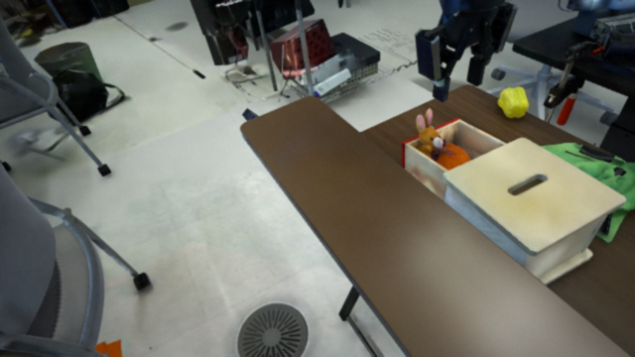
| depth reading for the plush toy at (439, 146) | 22.0 inches |
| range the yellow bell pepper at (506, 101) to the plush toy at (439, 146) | 11.0 inches |
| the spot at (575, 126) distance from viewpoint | 69.1 inches |
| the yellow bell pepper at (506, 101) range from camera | 28.8 inches |
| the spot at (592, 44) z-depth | 30.2 inches |
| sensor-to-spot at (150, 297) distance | 53.4 inches |
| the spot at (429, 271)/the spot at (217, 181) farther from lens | the spot at (217, 181) |
